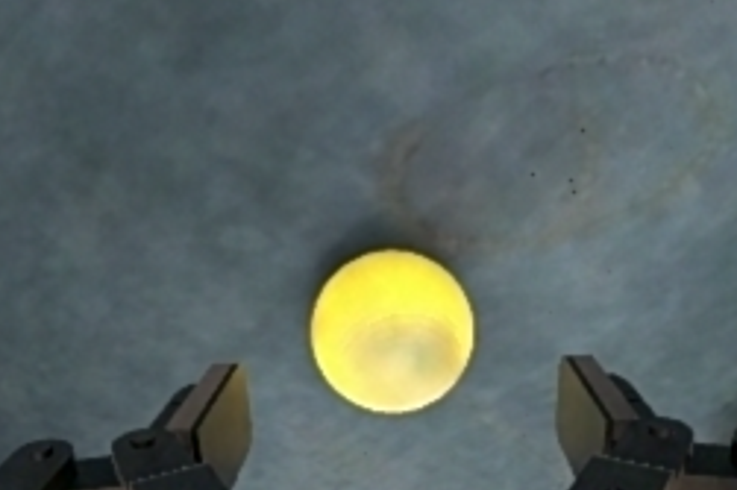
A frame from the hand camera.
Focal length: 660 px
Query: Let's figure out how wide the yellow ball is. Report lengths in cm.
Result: 4.7
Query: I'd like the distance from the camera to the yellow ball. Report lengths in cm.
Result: 18.1
